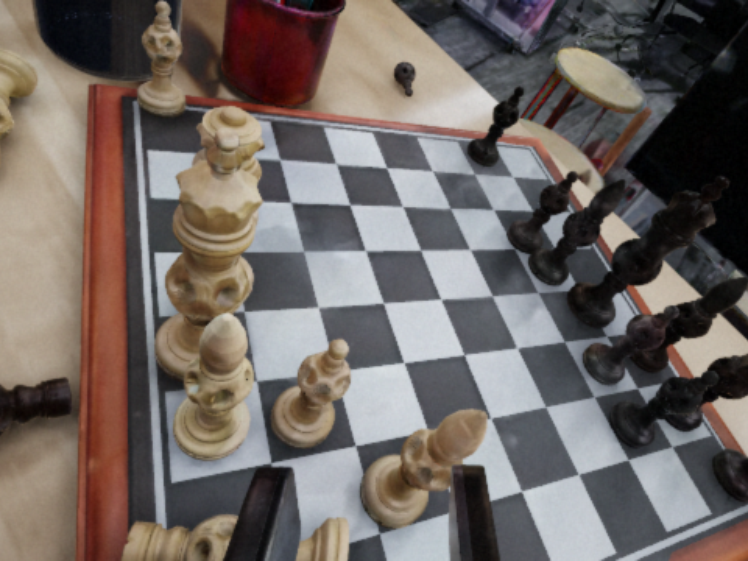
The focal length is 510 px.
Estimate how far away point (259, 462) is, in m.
0.223
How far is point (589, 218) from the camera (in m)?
0.330
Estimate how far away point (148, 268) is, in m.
0.260
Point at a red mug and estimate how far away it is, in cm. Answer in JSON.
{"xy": [253, 61], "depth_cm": 37.8}
